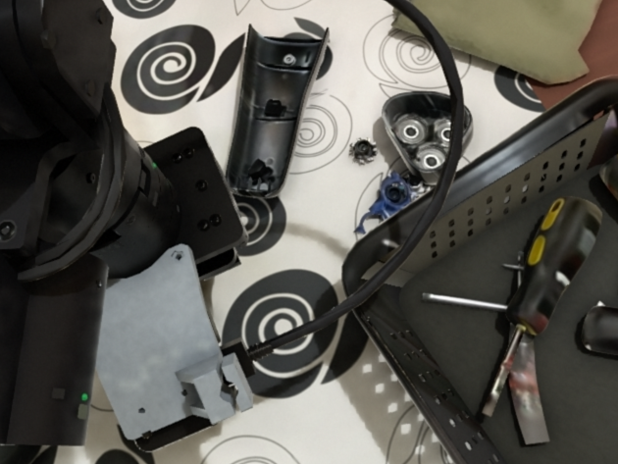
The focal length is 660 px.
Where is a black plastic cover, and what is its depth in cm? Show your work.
Location: (278, 80)
Endpoints: (238, 104), (304, 114)
Size in pixels = √((304 - 238)² + (114 - 104)²) = 67 px
Physical size ≈ 4.2 cm
Distance from the camera = focal length · physical size / size in pixels = 660 · 4.2 / 67 = 41.4 cm
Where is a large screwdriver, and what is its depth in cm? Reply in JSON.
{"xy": [542, 276], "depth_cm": 33.6}
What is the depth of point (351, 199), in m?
0.402
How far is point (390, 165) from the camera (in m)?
0.406
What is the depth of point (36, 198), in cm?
18.4
